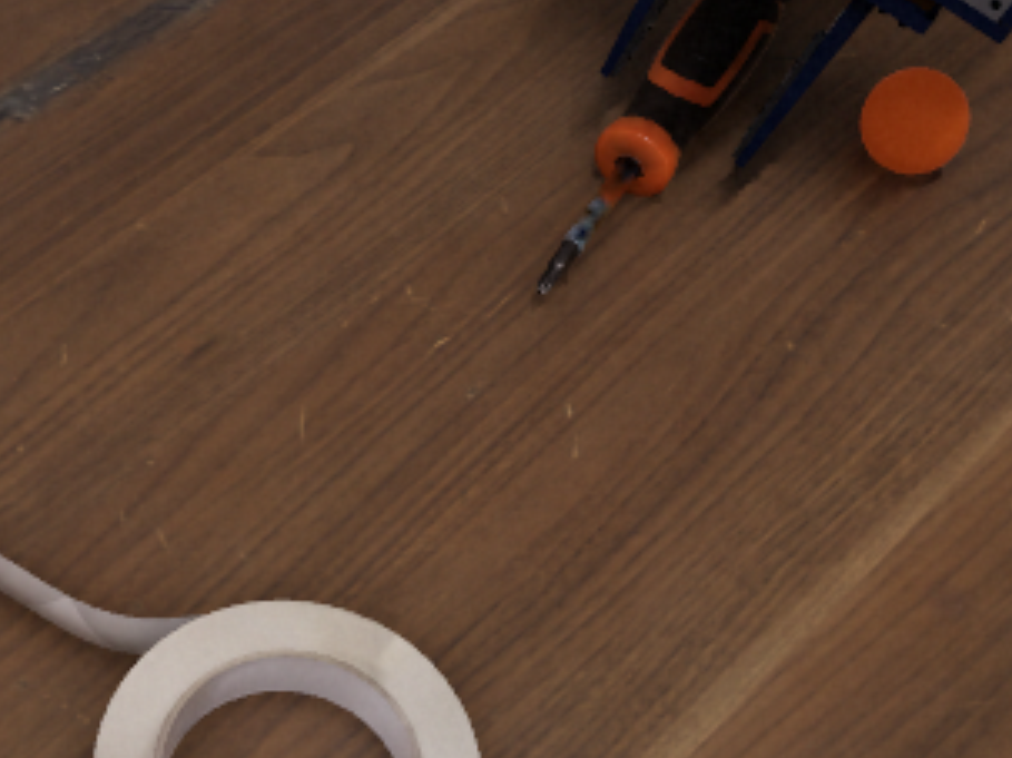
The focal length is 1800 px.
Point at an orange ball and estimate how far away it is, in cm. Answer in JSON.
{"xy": [930, 128], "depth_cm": 69.8}
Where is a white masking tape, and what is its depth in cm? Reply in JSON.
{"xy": [131, 752], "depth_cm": 53.7}
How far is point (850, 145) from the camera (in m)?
0.738
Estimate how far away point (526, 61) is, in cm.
74.5
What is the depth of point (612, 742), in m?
0.582
